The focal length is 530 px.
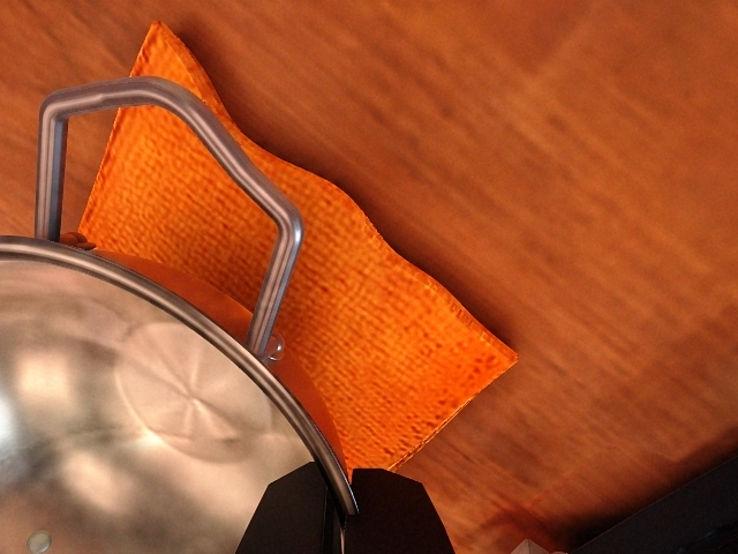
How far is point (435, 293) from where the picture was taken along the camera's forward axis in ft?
0.368

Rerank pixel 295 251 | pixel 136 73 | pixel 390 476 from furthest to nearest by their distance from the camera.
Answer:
1. pixel 136 73
2. pixel 390 476
3. pixel 295 251

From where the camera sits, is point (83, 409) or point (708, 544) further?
point (83, 409)

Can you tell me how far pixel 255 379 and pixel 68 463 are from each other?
3.40 inches

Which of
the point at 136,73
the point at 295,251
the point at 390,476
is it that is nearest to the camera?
the point at 295,251

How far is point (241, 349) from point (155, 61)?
0.072m

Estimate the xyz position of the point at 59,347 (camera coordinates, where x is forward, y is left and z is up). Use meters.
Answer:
(0.119, 0.069, -0.016)

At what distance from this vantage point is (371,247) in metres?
0.112

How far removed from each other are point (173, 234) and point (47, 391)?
46 mm

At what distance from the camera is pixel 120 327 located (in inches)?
4.57

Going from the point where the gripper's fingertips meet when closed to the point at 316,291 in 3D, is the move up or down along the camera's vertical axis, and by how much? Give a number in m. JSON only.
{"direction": "up", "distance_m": 0.036}

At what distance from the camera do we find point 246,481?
125mm

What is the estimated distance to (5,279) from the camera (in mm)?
98

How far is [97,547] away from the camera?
127mm

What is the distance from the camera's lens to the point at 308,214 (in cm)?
11.3

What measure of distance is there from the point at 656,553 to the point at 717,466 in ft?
0.074

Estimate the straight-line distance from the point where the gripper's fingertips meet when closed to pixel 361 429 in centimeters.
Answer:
4.0

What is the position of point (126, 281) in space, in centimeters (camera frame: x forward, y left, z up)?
(7.1, 3.2, -0.1)

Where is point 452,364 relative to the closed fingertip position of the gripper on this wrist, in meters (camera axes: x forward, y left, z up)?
(0.023, -0.022, 0.020)

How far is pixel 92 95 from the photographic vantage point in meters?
0.062

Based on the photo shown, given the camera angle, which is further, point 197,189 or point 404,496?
point 197,189

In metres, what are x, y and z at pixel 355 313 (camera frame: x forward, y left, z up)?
(0.121, 0.003, -0.008)

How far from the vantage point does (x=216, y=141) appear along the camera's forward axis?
0.060 metres

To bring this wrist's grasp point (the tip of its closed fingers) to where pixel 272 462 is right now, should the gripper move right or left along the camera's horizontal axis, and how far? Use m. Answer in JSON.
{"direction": "left", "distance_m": 0.019}

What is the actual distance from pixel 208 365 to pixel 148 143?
0.167 ft

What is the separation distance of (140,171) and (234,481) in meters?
0.076

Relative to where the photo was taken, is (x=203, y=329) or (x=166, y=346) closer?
(x=203, y=329)
